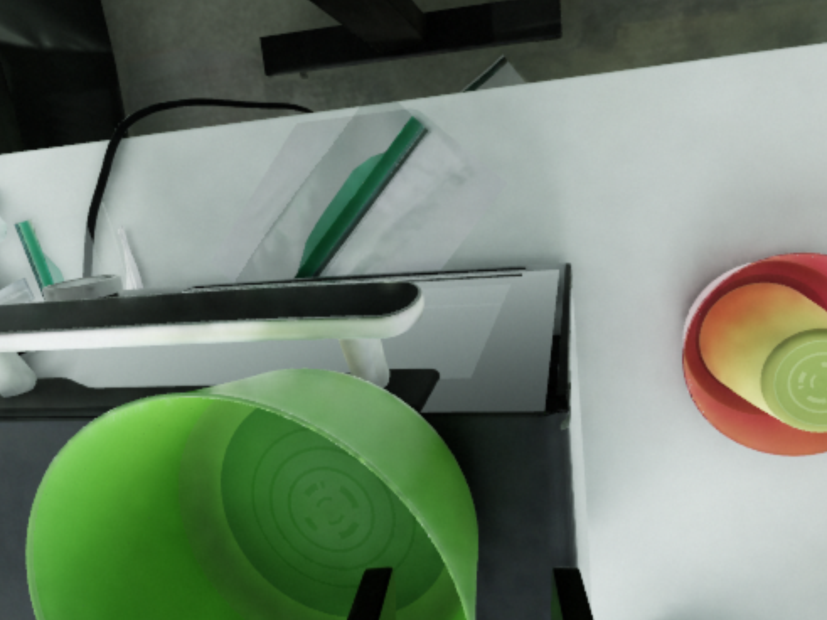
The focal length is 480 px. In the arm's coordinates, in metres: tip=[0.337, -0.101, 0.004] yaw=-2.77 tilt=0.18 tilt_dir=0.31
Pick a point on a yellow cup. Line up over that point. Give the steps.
Yellow cup: at (807, 373)
Spot straight below the gripper: (476, 580)
Offset right in the image ≈ 0.137 m
Offset up in the image ≈ 0.018 m
Image right, in the arm's axes = (cos(yaw), sin(yaw)) = (cos(-2.77), sin(-2.77)) = (-0.932, -0.363)
Image up, in the arm's axes = (-sin(yaw), cos(yaw)) = (0.363, -0.932)
Move = offset right × image right + offset up × image up = 0.137 × (-0.932, -0.363) + 0.018 × (0.363, -0.932) = (-0.121, -0.067) m
Goal = tip + move = (0.337, -0.101) + (-0.121, -0.067) = (0.216, -0.168) m
Length of the move = √((-0.121)² + (-0.067)²) = 0.138 m
Lined up already (within 0.02 m)? 0.138 ≥ 0.02, so no
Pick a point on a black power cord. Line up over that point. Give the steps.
Black power cord: at (150, 108)
Spot straight below the gripper: (476, 580)
Offset right in the image ≈ -0.319 m
Offset up in the image ≈ 0.178 m
Image right, in the arm's axes = (cos(yaw), sin(yaw)) = (cos(-2.77), sin(-2.77)) = (-0.932, -0.363)
Image up, in the arm's axes = (-sin(yaw), cos(yaw)) = (0.363, -0.932)
Move = offset right × image right + offset up × image up = -0.319 × (-0.932, -0.363) + 0.178 × (0.363, -0.932) = (0.362, -0.050) m
Goal = tip + move = (0.337, -0.101) + (0.362, -0.050) = (0.699, -0.151) m
Length of the move = √(0.362² + (-0.050)²) = 0.365 m
Lined up already (within 0.02 m)? 0.365 ≥ 0.02, so no
